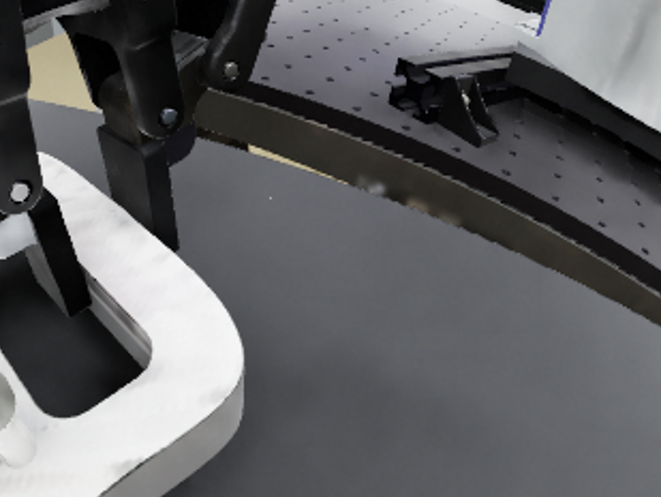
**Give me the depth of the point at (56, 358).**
Approximately 134 mm.

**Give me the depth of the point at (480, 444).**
Approximately 143 mm.

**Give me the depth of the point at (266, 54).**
Approximately 335 mm.

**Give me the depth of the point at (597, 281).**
Approximately 260 mm.

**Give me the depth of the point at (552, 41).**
Approximately 318 mm.

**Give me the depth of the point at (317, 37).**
Approximately 386 mm.

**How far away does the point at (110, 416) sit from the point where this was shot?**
Approximately 86 mm.

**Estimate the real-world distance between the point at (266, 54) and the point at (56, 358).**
Approximately 265 mm.

